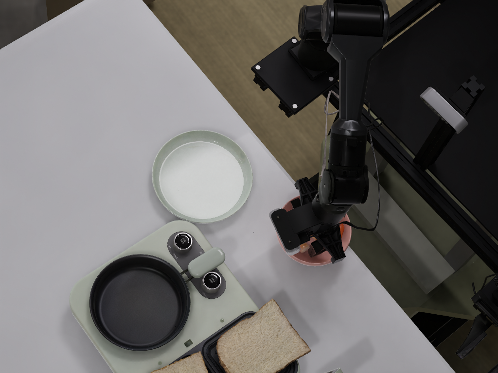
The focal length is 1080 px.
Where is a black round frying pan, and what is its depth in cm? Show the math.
Position in the image: (150, 288)
Opposite edges: (155, 256), (162, 345)
Size in pixels = sqrt((162 - 155)^2 + (345 - 256)^2) = 89 px
Real size: about 15.1 cm
Distance from the camera = focal length * real size / size in pixels = 1080 * 15.1 / 89 = 183.2 cm
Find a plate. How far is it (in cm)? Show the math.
Position in the image: (200, 167)
Opposite edges: (151, 176), (252, 176)
Size in pixels = 252 - 151 = 101 px
Real size: about 18.1 cm
Distance from the camera = focal length * real size / size in pixels = 1080 * 18.1 / 101 = 193.5 cm
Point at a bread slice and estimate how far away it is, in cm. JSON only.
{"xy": [269, 345], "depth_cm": 176.8}
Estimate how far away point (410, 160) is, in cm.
205.6
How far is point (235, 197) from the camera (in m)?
1.937
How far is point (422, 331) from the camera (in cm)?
250.3
